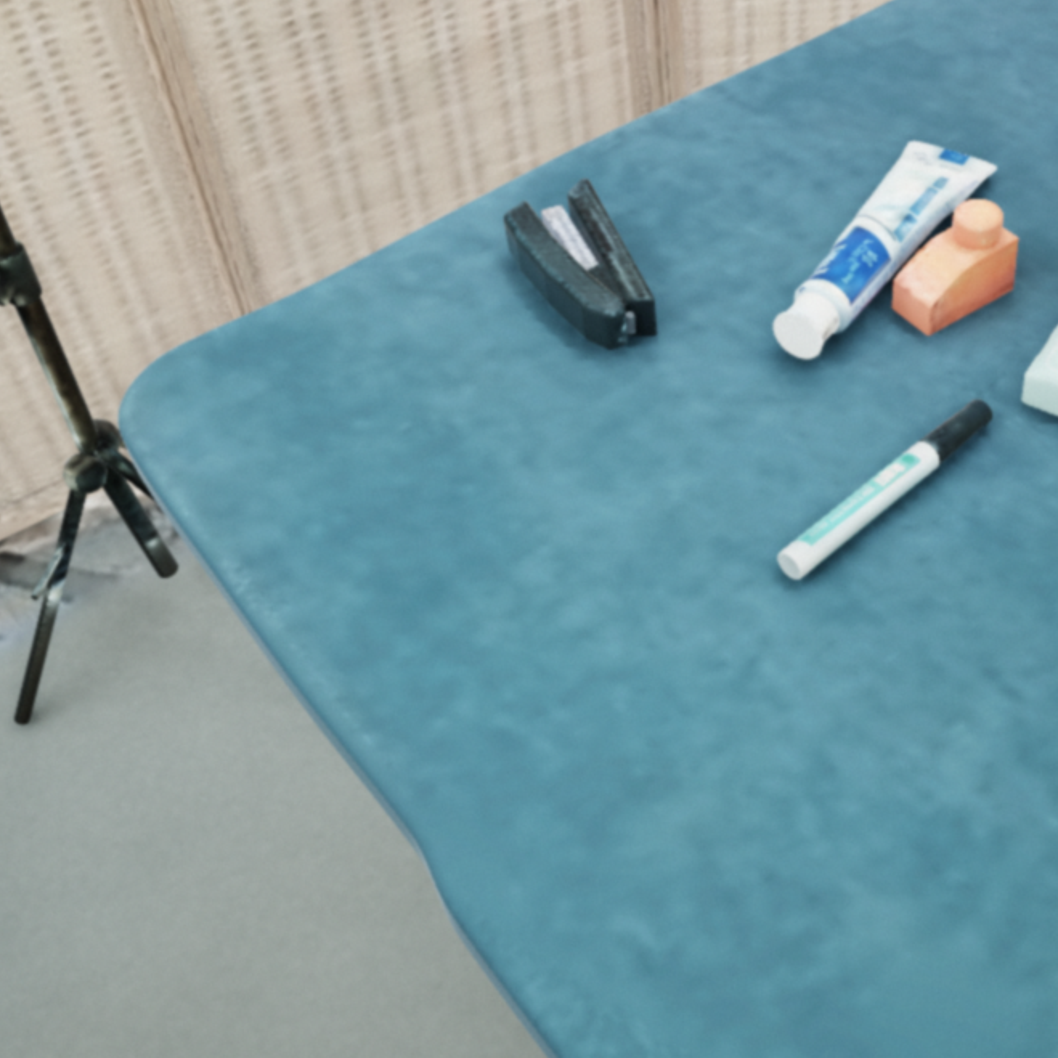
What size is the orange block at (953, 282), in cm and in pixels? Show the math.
Physical span ≈ 7.0 cm
Edges: (915, 326), (1003, 227)
Apparent span = √((1003 − 915)² + (326 − 227)²) = 132 px
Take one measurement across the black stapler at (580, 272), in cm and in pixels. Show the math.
Physical span ≈ 5.6 cm
Edges: (541, 294), (626, 247)
Apparent span = √((626 − 541)² + (294 − 247)²) = 97 px
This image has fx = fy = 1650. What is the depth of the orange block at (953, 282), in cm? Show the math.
Depth = focal length × physical span ÷ apparent span = 1650 × 7.0 ÷ 132 = 87.5 cm
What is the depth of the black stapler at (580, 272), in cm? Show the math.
Depth = focal length × physical span ÷ apparent span = 1650 × 5.6 ÷ 97 = 95.3 cm
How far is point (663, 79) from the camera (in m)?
1.851
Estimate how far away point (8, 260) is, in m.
1.359
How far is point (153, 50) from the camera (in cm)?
155.0
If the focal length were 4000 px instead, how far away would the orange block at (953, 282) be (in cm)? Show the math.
Depth = focal length × physical span ÷ apparent span = 4000 × 7.0 ÷ 132 = 212.1 cm
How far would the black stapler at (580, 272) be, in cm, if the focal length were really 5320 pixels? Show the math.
Depth = focal length × physical span ÷ apparent span = 5320 × 5.6 ÷ 97 = 307.1 cm
